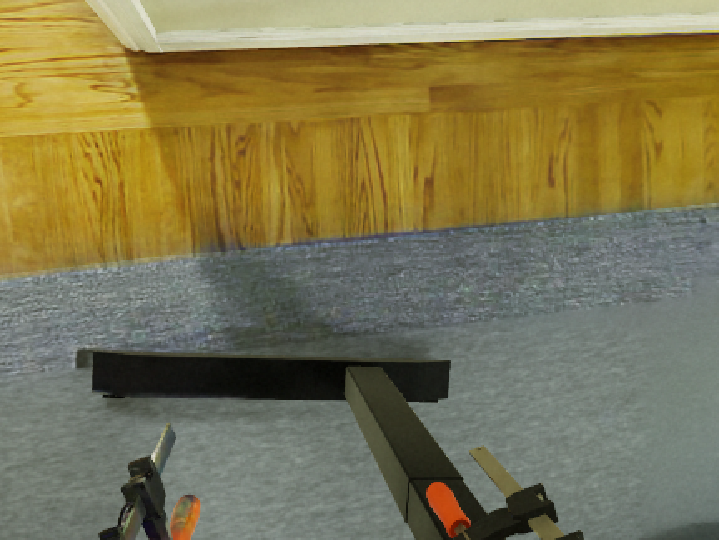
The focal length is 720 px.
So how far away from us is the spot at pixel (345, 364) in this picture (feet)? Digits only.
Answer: 4.5
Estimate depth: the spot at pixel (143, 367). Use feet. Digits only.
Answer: 4.3
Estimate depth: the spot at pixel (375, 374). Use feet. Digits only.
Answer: 4.4
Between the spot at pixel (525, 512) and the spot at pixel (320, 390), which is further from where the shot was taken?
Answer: spot at pixel (320, 390)
